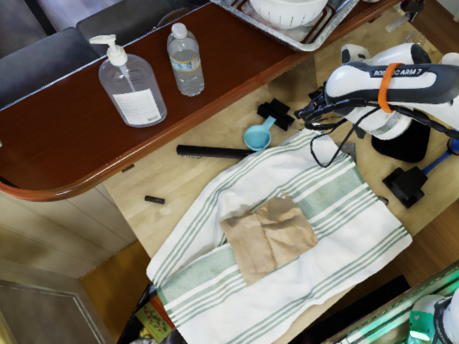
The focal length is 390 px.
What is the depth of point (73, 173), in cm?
83.2
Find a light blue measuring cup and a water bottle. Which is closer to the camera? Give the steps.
Light blue measuring cup: pixel (262, 134), depth ≈ 106.5 cm
Water bottle: pixel (184, 64), depth ≈ 80.2 cm
Comparison: 80.2 < 106.5
Answer: water bottle
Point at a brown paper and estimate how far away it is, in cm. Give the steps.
Pixel: (262, 252)
Endpoints: (234, 254), (305, 218)
Size in pixels = √((305 − 234)² + (254 − 218)²) = 80 px
Physical size ≈ 20.0 cm
Depth = focal length × physical size ÷ size in pixels = 390 × 20.0 ÷ 80 = 97.5 cm
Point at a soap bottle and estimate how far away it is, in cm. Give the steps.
Pixel: (146, 100)
Endpoints: (110, 98), (156, 82)
Size in pixels = √((156 − 110)² + (98 − 82)²) = 49 px
Physical size ≈ 9.9 cm
Depth = focal length × physical size ÷ size in pixels = 390 × 9.9 ÷ 49 = 78.8 cm
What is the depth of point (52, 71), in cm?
162.3
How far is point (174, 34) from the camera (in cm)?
74.8
